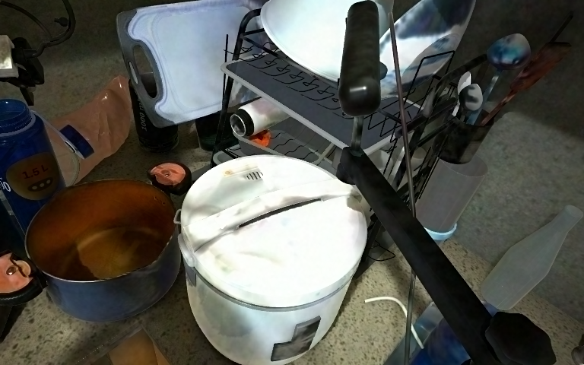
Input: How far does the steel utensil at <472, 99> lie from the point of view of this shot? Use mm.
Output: 596 millimeters
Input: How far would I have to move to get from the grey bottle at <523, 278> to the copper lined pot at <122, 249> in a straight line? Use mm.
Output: 748 millimeters
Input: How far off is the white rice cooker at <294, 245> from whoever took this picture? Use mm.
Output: 475 millimeters
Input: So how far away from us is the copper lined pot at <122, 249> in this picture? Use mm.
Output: 725 millimeters
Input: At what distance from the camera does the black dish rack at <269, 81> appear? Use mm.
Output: 777 millimeters
